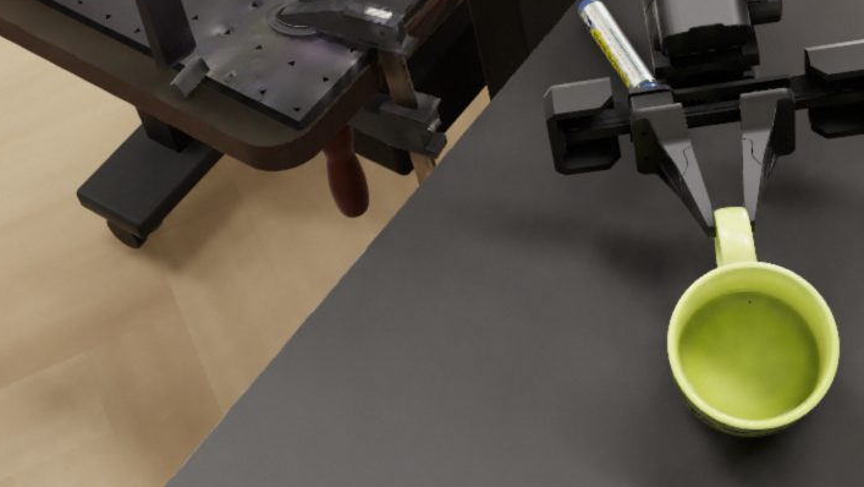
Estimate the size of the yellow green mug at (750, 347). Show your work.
Actual size ≈ 8.5 cm
Edge pixels: (694, 282), (807, 412)
Size in pixels = √((807 - 694)² + (412 - 282)²) = 172 px
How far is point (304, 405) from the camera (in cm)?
113.0
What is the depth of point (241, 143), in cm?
123.5
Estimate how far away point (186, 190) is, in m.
2.171
